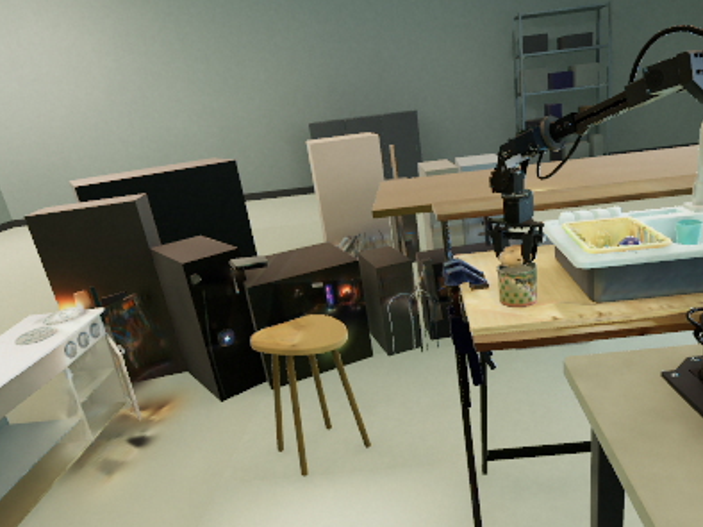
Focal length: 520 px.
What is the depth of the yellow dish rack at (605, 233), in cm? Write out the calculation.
True size ≈ 13.7 cm
Edges: (571, 238), (656, 230)
Size in the image = √((656 - 571)² + (238 - 230)²) = 85 px
Depth = focal length · true size / size in the image = 520 · 13.7 / 85 = 83.8 cm
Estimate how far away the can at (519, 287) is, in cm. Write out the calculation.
True size ≈ 6.2 cm
Edges: (497, 287), (536, 287)
Size in the image = 536 - 497 = 39 px
Depth = focal length · true size / size in the image = 520 · 6.2 / 39 = 82.7 cm
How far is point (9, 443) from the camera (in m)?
1.78
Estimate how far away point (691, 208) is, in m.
0.96
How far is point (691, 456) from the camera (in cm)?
51.1
